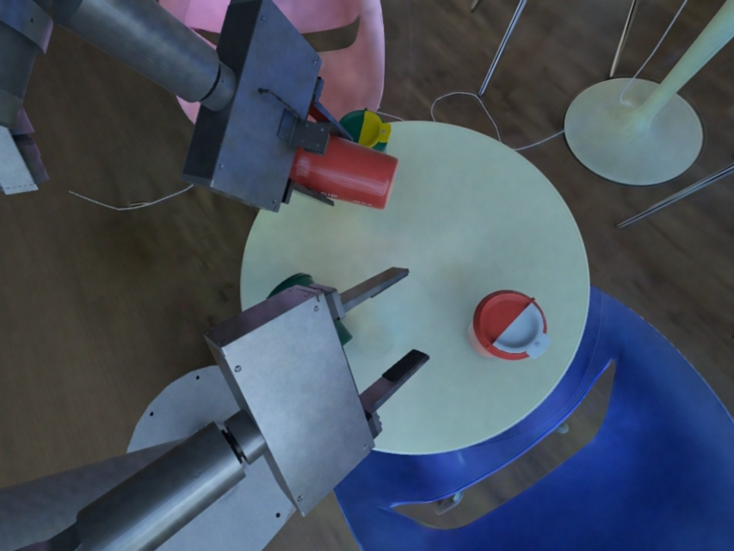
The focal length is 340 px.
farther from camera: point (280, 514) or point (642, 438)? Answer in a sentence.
Point (280, 514) is the farther one.

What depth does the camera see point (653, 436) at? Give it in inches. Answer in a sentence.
It's 21.8 inches away.

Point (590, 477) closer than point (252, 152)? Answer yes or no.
no

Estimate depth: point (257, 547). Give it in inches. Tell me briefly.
About 34.0 inches.

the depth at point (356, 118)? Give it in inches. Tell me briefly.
Looks like 21.3 inches.

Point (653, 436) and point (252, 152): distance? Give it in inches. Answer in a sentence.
I get 28.5 inches.

